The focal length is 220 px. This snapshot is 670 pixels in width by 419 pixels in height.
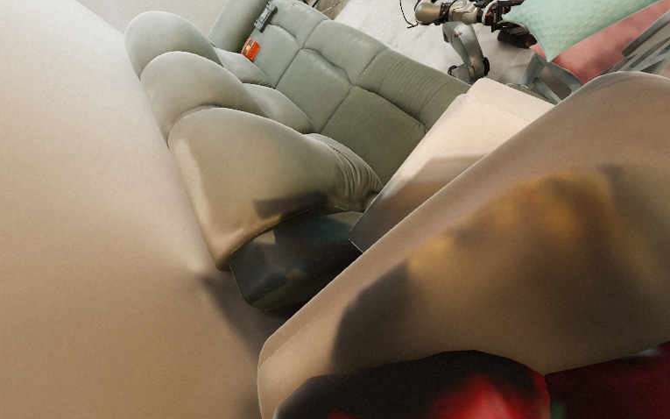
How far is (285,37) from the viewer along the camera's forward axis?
4.775ft

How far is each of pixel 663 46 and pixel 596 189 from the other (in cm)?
106.4

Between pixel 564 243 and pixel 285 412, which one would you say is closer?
pixel 564 243

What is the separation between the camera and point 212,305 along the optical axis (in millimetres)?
497

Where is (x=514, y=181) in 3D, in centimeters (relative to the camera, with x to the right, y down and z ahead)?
(17.9, -2.9, 22.2)

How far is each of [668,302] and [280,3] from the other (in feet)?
7.024

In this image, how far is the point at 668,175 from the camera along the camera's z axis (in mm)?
180

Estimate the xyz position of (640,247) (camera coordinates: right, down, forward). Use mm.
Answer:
(233, 29, 170)

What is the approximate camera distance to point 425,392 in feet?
0.600

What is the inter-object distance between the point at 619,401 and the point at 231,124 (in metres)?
0.859

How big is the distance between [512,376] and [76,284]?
0.576 m

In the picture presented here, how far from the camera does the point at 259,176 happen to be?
0.584 meters

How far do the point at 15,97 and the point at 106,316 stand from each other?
0.622m

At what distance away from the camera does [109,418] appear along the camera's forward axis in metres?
0.275

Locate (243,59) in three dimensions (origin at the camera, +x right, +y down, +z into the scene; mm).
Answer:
(-632, -1032, 1514)

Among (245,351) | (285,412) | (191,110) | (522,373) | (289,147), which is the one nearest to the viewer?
(522,373)

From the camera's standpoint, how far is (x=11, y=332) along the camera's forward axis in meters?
0.270

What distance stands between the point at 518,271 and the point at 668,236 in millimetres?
101

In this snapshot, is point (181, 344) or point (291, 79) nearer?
point (181, 344)

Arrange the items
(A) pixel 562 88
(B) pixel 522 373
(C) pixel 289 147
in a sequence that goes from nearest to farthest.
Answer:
1. (B) pixel 522 373
2. (C) pixel 289 147
3. (A) pixel 562 88

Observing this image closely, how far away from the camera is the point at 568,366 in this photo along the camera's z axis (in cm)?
16.8

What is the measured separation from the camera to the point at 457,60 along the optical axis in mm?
1362
